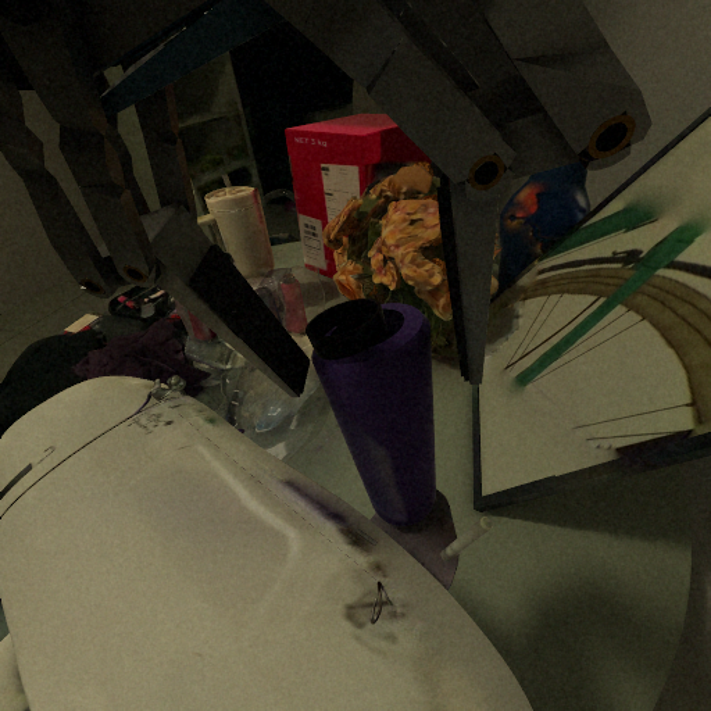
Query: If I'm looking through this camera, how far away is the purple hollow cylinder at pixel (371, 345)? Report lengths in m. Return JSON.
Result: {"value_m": 0.120}
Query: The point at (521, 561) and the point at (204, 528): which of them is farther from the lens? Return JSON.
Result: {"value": "point at (521, 561)"}
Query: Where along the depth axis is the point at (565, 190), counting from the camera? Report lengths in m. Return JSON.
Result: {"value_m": 0.549}
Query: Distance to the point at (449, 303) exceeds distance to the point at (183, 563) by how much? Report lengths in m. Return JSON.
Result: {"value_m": 0.340}
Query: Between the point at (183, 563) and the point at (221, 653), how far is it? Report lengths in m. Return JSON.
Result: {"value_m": 0.041}
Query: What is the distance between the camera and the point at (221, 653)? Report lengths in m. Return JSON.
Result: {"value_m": 0.120}
